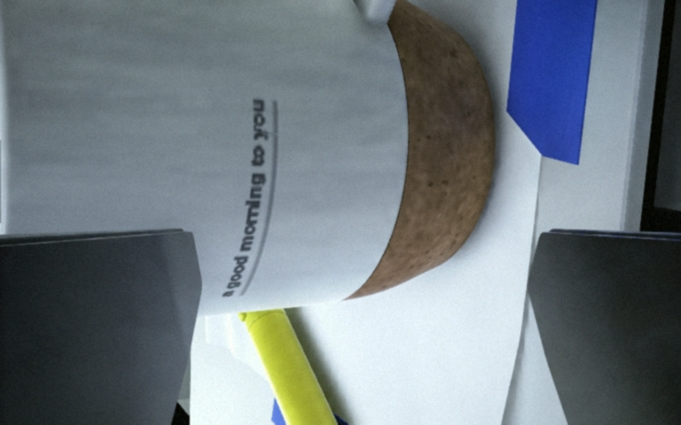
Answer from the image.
<question>Where is the yellow highlighter near (298, 373) left-right relative to the gripper fingers, and how far? In cm, please.</question>
<answer>1.9 cm left</answer>
<question>how far till the fingertips are even with the yellow highlighter near (298, 373)
In cm, please.</question>
<answer>8.2 cm</answer>
<question>Does the ray from the fingers go within 2 cm of pixel (595, 96)? Yes or no?</question>
<answer>no</answer>
<question>Tell me if pixel (26, 231) is further right than the fingers. Yes or no?</question>
<answer>no</answer>
<question>Would moving the gripper 9 cm in its pointing direction leave it still before pixel (595, 96)? Yes or no?</question>
<answer>no</answer>
<question>how far is pixel (301, 315) off the gripper centerline, left or right? In cm, please.</question>
<answer>1.9 cm left</answer>
<question>What's the forward offset of pixel (301, 315) from the fingertips along the tool axis? In cm, please.</question>
<answer>10.9 cm</answer>
<question>How far is pixel (26, 231) in front of your fingers, counting only the direction they point? In cm, please.</question>
<answer>1.6 cm</answer>
